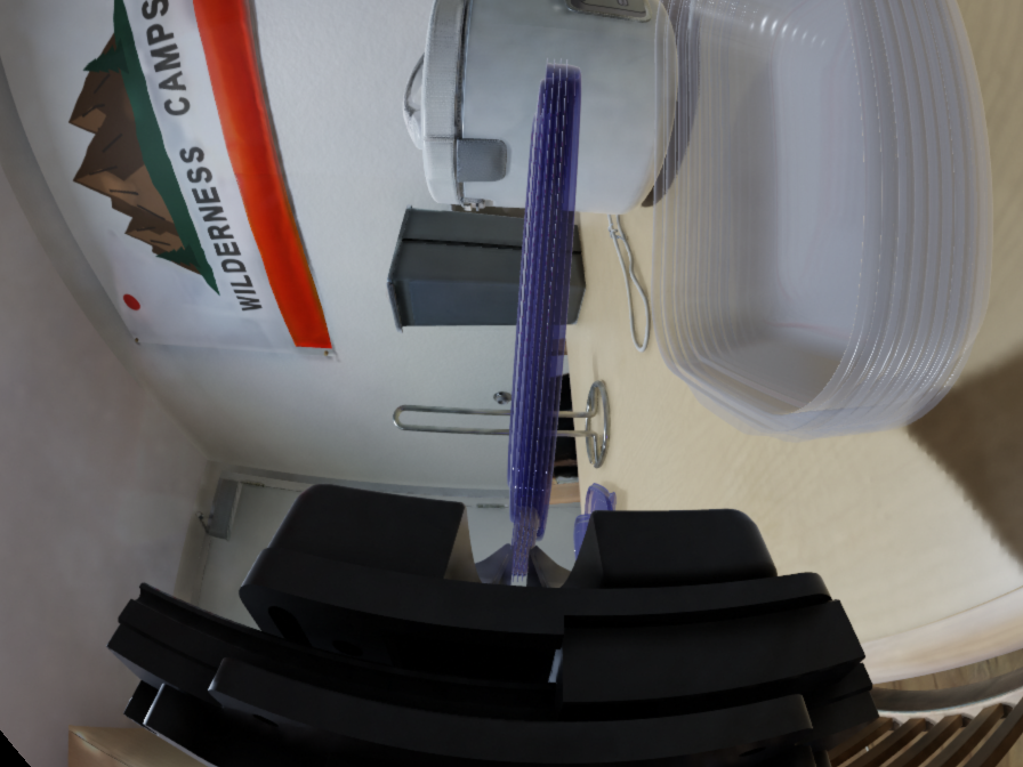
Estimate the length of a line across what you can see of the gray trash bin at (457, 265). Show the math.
Actual span ≈ 23.6 cm
Edge pixels: (449, 326), (458, 211)
Span in the image = √((458 - 449)² + (326 - 211)²) = 115 px
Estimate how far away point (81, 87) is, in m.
0.619
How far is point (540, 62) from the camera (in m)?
0.331
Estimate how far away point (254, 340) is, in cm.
132.0
